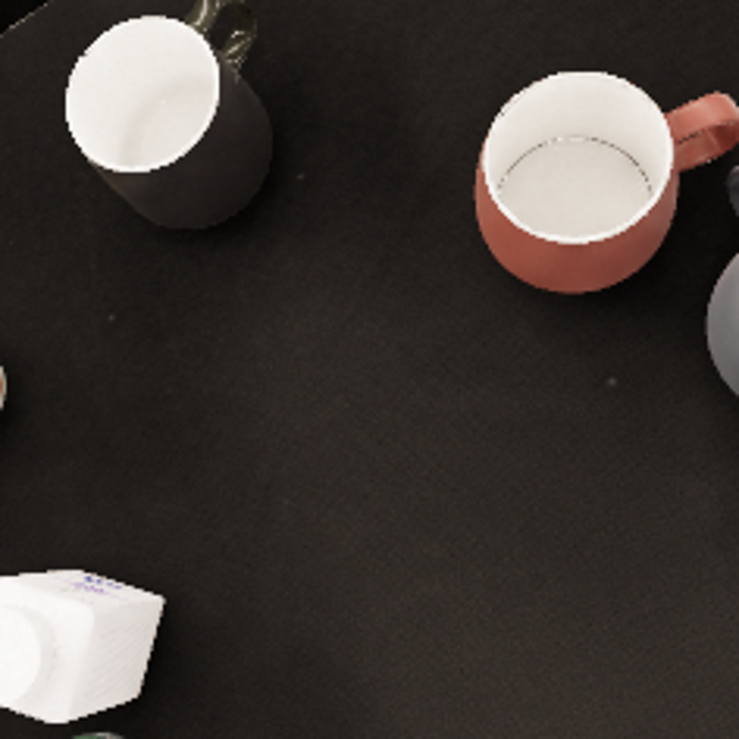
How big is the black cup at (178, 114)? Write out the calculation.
Real size ≈ 11.5 cm
Opposite edges: (139, 19), (223, 221)
Apparent size = sqrt((223 - 139)^2 + (221 - 19)^2) = 219 px
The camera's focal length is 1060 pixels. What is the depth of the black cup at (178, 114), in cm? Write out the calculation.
Depth = focal length * real size / apparent size = 1060 * 11.5 / 219 = 55.7 cm
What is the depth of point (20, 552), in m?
0.598
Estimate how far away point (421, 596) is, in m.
0.531
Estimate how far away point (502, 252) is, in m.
0.504
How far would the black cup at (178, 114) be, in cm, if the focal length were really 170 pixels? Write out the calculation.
Depth = focal length * real size / apparent size = 170 * 11.5 / 219 = 8.9 cm
